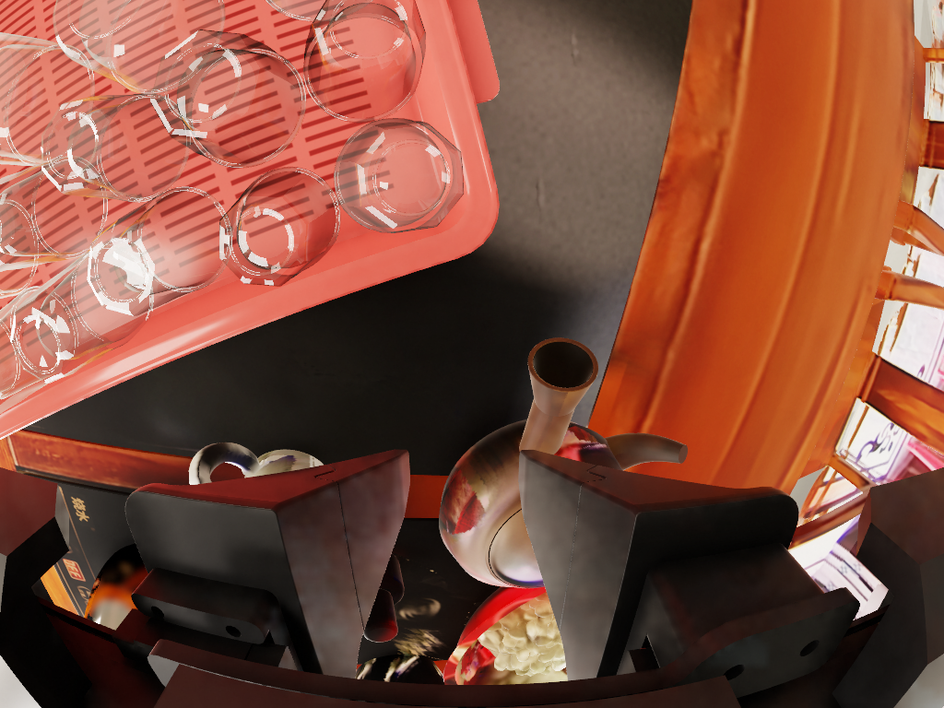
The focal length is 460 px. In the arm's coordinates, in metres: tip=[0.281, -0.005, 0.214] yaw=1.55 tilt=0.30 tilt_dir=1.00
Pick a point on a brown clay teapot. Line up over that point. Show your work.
Brown clay teapot: at (570, 367)
Where the gripper would land: (407, 321)
Error right in the image ≈ 0.061 m
Error up in the image ≈ -0.004 m
Image right, in the arm's axes = (cos(yaw), sin(yaw)) = (cos(1.55), sin(1.55)) = (0.021, 1.000)
Image up, in the arm's axes = (-sin(yaw), cos(yaw)) = (-1.000, 0.021)
Move = error right × image right + error up × image up = 0.061 × (0.021, 1.000) + (-0.004) × (-1.000, 0.021) = (0.005, 0.061) m
Goal = tip + move = (0.281, -0.005) + (0.005, 0.061) = (0.286, 0.056) m
Distance to move = √(0.005² + 0.061²) = 0.061 m
Already lined up (within 0.02 m)? 0.061 ≥ 0.02, so no
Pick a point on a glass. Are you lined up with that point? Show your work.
Glass: at (380, 65)
Where the gripper would land: (407, 321)
Error right in the image ≈ -0.015 m
Error up in the image ≈ 0.109 m
Image right, in the arm's axes = (cos(yaw), sin(yaw)) = (cos(1.55), sin(1.55)) = (0.021, 1.000)
Image up, in the arm's axes = (-sin(yaw), cos(yaw)) = (-1.000, 0.021)
Move = error right × image right + error up × image up = -0.015 × (0.021, 1.000) + 0.109 × (-1.000, 0.021) = (-0.109, -0.013) m
Goal = tip + move = (0.281, -0.005) + (-0.109, -0.013) = (0.172, -0.018) m
Distance to move = √((-0.109)² + (-0.013)²) = 0.110 m
Lined up (within 0.02 m)? 0.110 ≥ 0.02, so no
